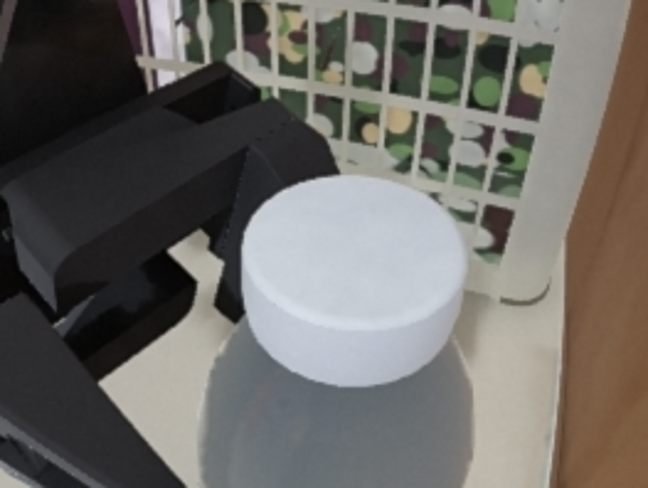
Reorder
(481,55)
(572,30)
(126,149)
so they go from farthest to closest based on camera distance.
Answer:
(481,55), (572,30), (126,149)

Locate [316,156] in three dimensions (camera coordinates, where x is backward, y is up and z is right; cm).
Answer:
(-14.1, 2.0, -0.2)

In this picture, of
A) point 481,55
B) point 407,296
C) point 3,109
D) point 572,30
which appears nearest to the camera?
point 407,296

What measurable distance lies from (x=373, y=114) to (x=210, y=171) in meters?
0.170

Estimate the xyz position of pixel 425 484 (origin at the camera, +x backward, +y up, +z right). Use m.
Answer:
(-0.089, -0.036, 0.016)

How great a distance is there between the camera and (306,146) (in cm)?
14.0

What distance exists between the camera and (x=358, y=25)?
25.9 cm

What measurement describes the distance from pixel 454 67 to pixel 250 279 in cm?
21.0

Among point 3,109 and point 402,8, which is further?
point 402,8

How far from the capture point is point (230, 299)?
17.5cm

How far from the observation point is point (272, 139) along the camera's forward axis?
13.7cm

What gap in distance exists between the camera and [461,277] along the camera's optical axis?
76 millimetres

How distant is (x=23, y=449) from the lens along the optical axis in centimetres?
12.7

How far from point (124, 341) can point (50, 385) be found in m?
0.060

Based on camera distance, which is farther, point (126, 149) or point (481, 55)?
point (481, 55)

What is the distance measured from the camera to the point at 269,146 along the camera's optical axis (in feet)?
0.444

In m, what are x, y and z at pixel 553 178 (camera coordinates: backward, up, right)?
(-0.265, 0.027, 0.103)

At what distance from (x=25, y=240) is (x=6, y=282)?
3.1 cm

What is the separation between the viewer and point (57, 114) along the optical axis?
0.385ft

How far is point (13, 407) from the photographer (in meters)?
0.090

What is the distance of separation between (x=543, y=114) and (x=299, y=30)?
0.114 metres

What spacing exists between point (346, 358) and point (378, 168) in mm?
229

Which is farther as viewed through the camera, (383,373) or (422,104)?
(422,104)
